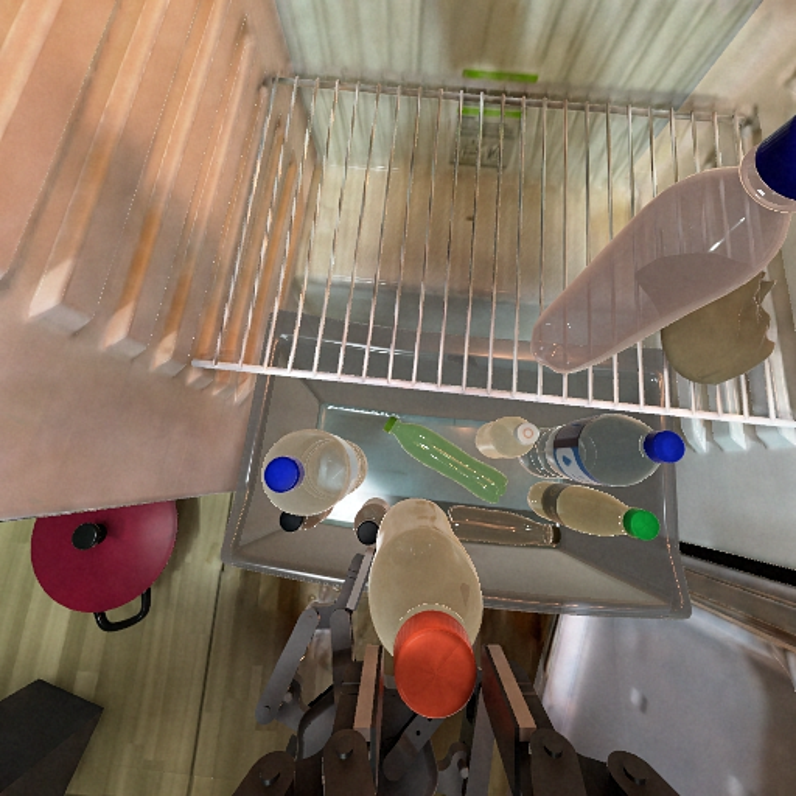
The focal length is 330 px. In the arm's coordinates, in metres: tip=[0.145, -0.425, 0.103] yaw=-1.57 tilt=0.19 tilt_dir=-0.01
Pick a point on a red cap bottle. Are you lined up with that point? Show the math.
Red cap bottle: pixel (404, 576)
Going straight down, the gripper lands at: (431, 665)
Error right in the image: about -0.011 m
Error up in the image: about 0.026 m
Image right, in the arm's axes = (cos(yaw), sin(yaw)) = (cos(-1.57), sin(-1.57)) = (0.001, -1.000)
Image up, in the arm's axes = (-sin(yaw), cos(yaw)) = (1.000, 0.001)
Move = error right * image right + error up * image up = -0.011 * (0.001, -1.000) + 0.026 * (1.000, 0.001) = (0.026, 0.011) m
Target = tip + move = (0.145, -0.425) + (0.026, 0.011) = (0.171, -0.414) m
Distance to move = sqrt(0.026^2 + 0.011^2) = 0.028 m
Lined up (within 0.02 m)? 0.028 >= 0.02, so no
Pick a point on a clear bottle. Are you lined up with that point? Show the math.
Clear bottle: pixel (474, 520)
Going straight down, the gripper lands at: (431, 665)
Error right in the image: about 0.112 m
Error up in the image: about 0.000 m
Image right, in the arm's axes = (cos(yaw), sin(yaw)) = (cos(-1.57), sin(-1.57)) = (0.001, -1.000)
Image up, in the arm's axes = (-sin(yaw), cos(yaw)) = (1.000, 0.001)
Move = error right * image right + error up * image up = 0.112 * (0.001, -1.000) + 0.000 * (1.000, 0.001) = (0.000, -0.112) m
Target = tip + move = (0.145, -0.425) + (0.000, -0.112) = (0.145, -0.537) m
Distance to move = sqrt(0.000^2 + (-0.112)^2) = 0.112 m
Lined up (within 0.02 m)? 0.112 >= 0.02, so no
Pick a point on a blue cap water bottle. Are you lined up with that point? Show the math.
Blue cap water bottle: pixel (579, 450)
Going straight down, the gripper lands at: (431, 665)
Error right in the image: about 0.197 m
Error up in the image: about 0.102 m
Image right, in the arm's axes = (cos(yaw), sin(yaw)) = (cos(-1.57), sin(-1.57)) = (0.001, -1.000)
Image up, in the arm's axes = (-sin(yaw), cos(yaw)) = (1.000, 0.001)
Move = error right * image right + error up * image up = 0.197 * (0.001, -1.000) + 0.102 * (1.000, 0.001) = (0.102, -0.197) m
Target = tip + move = (0.145, -0.425) + (0.102, -0.197) = (0.247, -0.622) m
Distance to move = sqrt(0.102^2 + (-0.197)^2) = 0.222 m
Lined up (within 0.02 m)? 0.222 >= 0.02, so no
